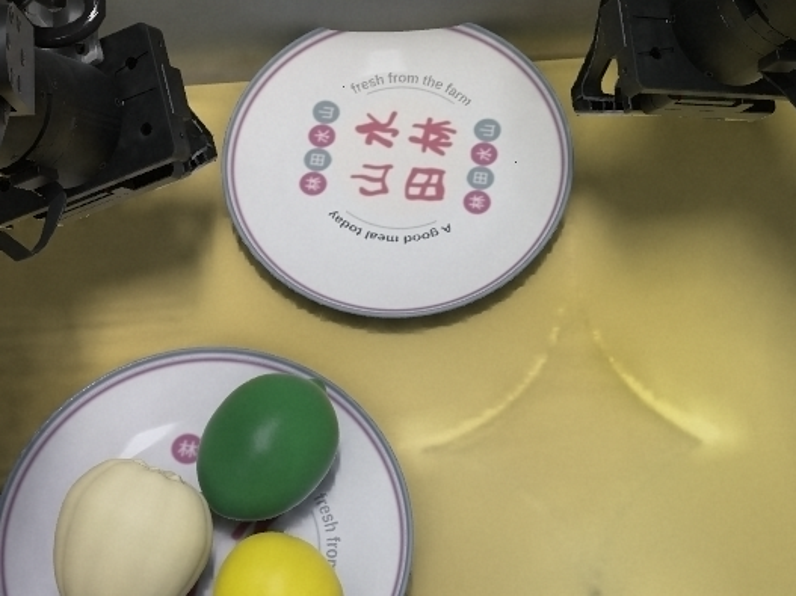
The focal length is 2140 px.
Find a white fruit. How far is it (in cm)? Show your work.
Position in the image: (160, 527)
Opposite edges: (56, 527), (212, 527)
Size in pixels = 212 - 56 = 156 px
True size ≈ 7.0 cm
Distance from the camera = focal length * true size / size in pixels = 2140 * 7.0 / 156 = 96.0 cm
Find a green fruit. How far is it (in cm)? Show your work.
Position in the image: (268, 454)
Opposite edges: (268, 374), (268, 519)
Size in pixels = 519 - 374 = 145 px
True size ≈ 6.6 cm
Distance from the camera = focal length * true size / size in pixels = 2140 * 6.6 / 145 = 97.4 cm
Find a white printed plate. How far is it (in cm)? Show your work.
Position in the image: (420, 202)
Opposite edges: (222, 177), (573, 166)
Size in pixels = sqrt((573 - 222)^2 + (177 - 166)^2) = 351 px
True size ≈ 17.9 cm
Distance from the camera = focal length * true size / size in pixels = 2140 * 17.9 / 351 = 109.1 cm
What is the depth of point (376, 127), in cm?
111.4
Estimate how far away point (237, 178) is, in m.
1.088
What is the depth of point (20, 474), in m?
1.011
